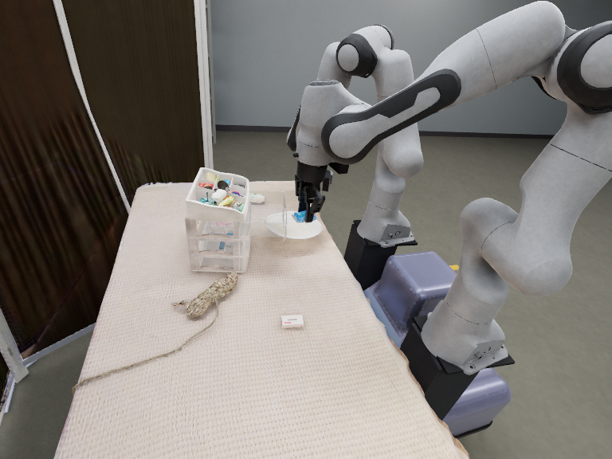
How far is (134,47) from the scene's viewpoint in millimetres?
1245

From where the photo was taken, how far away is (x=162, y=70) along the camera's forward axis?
1.379 m

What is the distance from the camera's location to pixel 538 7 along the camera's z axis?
1.582ft

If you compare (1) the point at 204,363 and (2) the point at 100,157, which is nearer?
(1) the point at 204,363

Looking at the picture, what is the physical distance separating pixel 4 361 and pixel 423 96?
169.2 cm

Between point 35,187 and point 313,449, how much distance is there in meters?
1.154

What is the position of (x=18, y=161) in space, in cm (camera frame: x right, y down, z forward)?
(-89.1, -21.1, 97.1)

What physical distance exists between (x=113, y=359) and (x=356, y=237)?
0.865 metres

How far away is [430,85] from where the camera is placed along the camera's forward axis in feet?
1.727

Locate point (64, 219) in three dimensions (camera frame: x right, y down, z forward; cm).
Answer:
(-88.4, -3.6, 114.4)

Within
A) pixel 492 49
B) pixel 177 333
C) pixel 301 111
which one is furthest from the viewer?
pixel 177 333

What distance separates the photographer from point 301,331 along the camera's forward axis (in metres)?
0.805

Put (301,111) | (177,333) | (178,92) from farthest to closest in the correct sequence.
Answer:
(178,92) → (177,333) → (301,111)

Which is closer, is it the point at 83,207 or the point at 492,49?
the point at 492,49

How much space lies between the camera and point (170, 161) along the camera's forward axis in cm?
155.8

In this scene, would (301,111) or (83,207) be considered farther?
(83,207)

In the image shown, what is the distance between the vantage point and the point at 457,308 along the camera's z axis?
28.48 inches

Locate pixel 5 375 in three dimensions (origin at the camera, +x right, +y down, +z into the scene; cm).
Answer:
(-116.0, 56.4, 120.7)

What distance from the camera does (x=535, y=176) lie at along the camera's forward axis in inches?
22.21

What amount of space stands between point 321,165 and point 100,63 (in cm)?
102.5

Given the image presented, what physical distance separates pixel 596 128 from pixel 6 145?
142.1 cm

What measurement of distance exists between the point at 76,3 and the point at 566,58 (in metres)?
1.377

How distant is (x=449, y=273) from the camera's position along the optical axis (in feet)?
3.380
